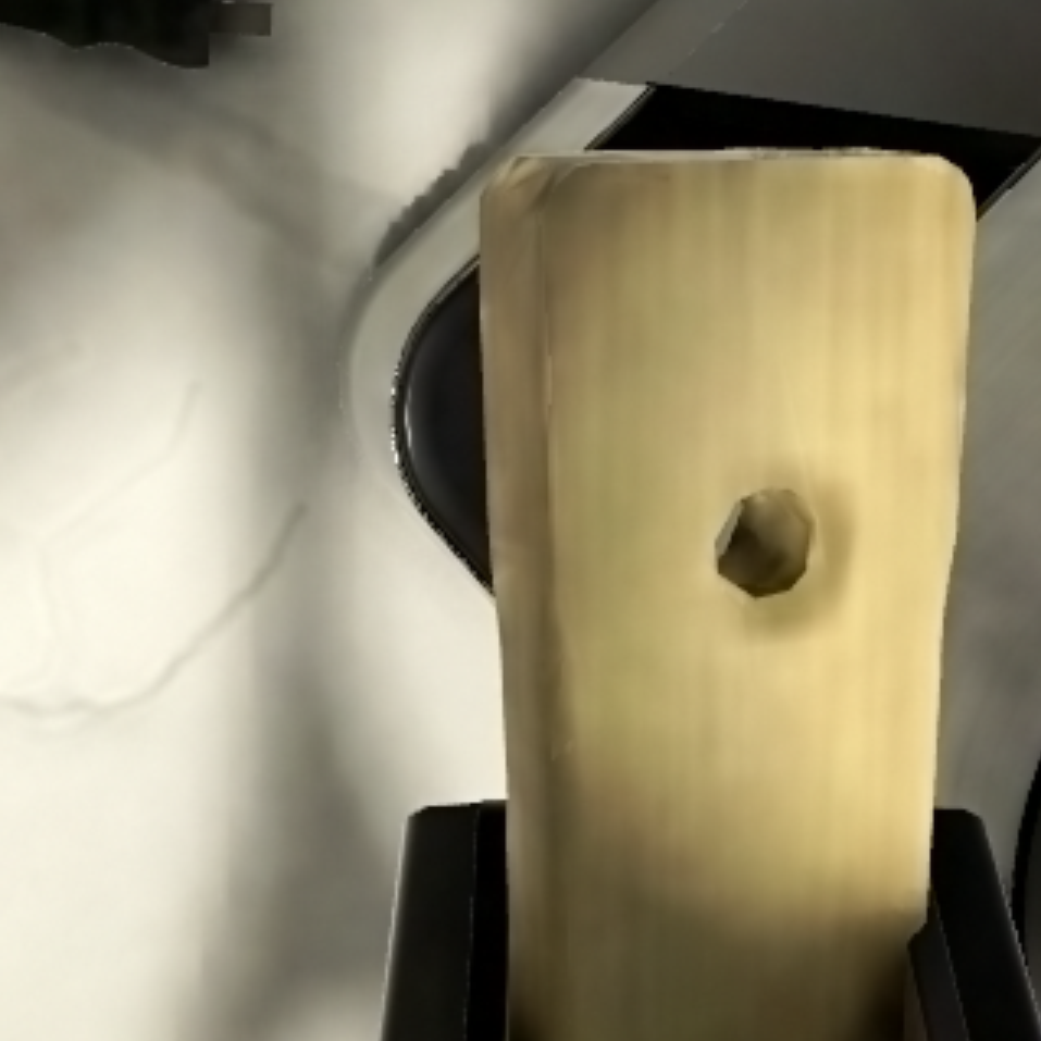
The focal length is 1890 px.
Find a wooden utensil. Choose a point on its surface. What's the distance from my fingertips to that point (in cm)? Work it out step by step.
Where the fingertips would meet: pixel (685, 906), depth ≈ 11.6 cm
Wooden utensil: pixel (788, 660), depth ≈ 9.4 cm
Ahead = object depth - fingertip depth = 9.4 - 11.6 = -2.2 cm
Right of the fingertips ≈ 0.4 cm
Down from the fingertips ≈ -1.9 cm
Straight-line distance = sqrt(ahead^2 + right^2 + down^2) = sqrt((-2.2)^2 + 0.4^2 + (-1.9)^2) = 2.9 cm
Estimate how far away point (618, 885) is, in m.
0.092
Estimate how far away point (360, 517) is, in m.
0.394
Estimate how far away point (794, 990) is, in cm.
9.7
